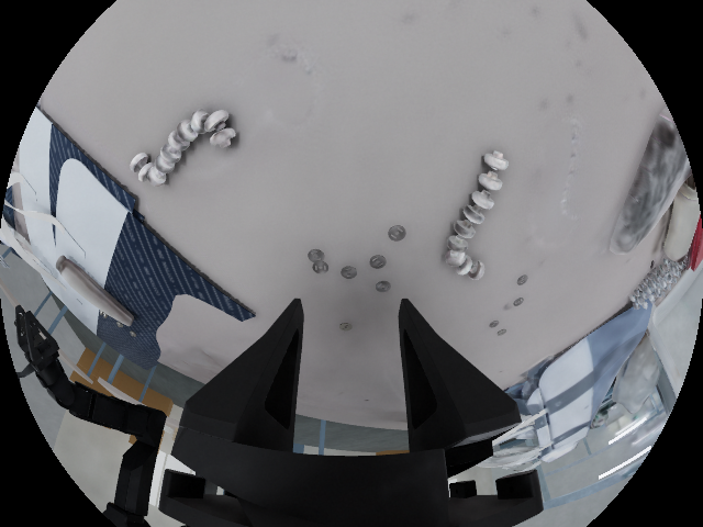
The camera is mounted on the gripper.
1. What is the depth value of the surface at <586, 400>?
28.9 cm.
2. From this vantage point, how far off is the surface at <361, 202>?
15.1 cm.
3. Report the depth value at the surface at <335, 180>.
14.2 cm.
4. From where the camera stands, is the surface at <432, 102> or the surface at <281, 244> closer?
The surface at <432, 102>.
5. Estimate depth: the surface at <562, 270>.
18.2 cm.
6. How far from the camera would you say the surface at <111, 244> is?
16.3 cm.
